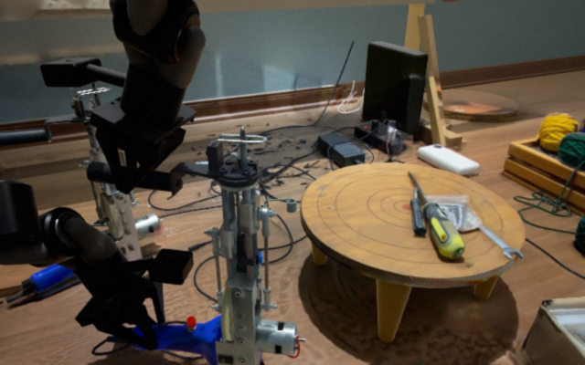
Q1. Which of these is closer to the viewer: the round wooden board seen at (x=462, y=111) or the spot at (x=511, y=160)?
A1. the spot at (x=511, y=160)

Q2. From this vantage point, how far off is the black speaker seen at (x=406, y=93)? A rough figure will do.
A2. 1.24 meters

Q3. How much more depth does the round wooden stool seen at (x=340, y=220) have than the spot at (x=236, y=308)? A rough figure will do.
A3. 0.15 meters

